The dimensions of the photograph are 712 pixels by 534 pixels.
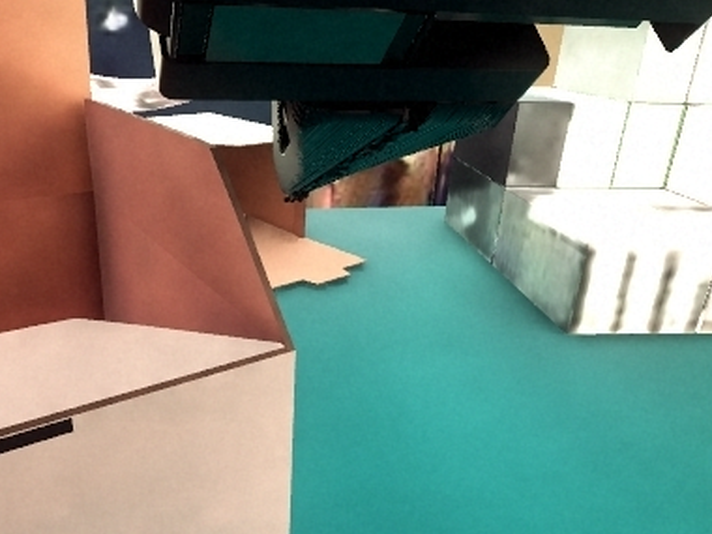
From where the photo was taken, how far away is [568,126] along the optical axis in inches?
31.76

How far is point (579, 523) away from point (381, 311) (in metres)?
0.318

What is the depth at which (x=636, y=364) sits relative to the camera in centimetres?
62.6

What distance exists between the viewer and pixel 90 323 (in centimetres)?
12.9

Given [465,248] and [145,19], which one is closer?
[145,19]

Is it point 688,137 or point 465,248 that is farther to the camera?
point 465,248

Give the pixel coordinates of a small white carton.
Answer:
(641,165)

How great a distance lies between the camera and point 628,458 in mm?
486

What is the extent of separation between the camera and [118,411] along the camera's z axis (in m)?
0.104

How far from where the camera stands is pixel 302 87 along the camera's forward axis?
0.102m

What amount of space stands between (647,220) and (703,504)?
34.4cm

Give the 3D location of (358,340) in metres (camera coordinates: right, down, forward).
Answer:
(-0.001, 0.074, 0.621)

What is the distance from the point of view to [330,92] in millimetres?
105

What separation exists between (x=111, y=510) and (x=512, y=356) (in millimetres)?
545

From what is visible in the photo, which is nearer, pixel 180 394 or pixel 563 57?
pixel 180 394

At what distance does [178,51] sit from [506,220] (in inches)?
29.55

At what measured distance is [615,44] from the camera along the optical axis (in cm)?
83.8

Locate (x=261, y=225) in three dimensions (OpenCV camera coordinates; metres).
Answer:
(-0.151, -0.063, 0.940)
